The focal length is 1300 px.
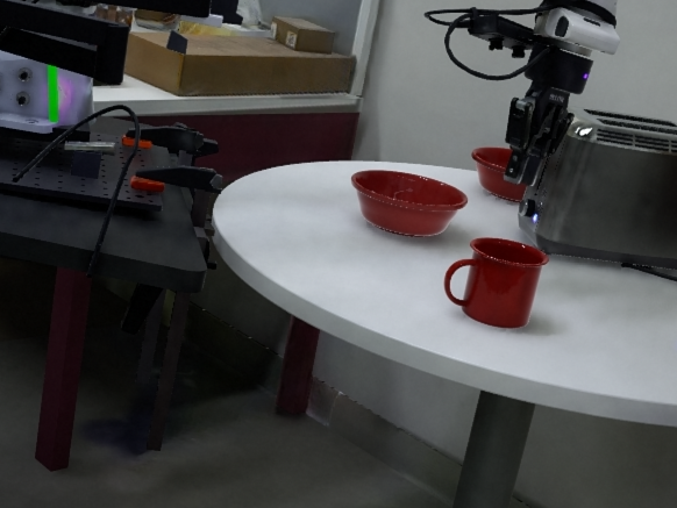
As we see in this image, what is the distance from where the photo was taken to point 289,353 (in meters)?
2.918

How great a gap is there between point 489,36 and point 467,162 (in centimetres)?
98.8

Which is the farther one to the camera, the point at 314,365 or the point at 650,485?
the point at 314,365

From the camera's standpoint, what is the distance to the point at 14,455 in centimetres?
253.2

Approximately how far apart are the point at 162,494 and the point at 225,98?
2.526 ft

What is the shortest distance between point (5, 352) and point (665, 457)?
4.948 ft

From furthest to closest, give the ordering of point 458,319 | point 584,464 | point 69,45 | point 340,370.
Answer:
point 340,370 → point 584,464 → point 458,319 → point 69,45

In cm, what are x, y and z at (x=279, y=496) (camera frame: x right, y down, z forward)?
(-11.6, 48.1, 256.9)

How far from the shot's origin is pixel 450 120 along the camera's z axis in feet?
8.478

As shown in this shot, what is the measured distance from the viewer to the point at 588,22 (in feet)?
4.965

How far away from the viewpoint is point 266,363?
3040 mm

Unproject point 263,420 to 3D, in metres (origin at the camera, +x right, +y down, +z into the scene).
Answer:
(-0.167, 0.370, 2.887)

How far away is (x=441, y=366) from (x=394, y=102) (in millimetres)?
1367

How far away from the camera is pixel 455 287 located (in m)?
1.606

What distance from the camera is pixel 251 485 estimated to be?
2.593m

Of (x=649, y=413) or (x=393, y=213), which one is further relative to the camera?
(x=393, y=213)

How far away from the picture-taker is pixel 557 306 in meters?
1.609
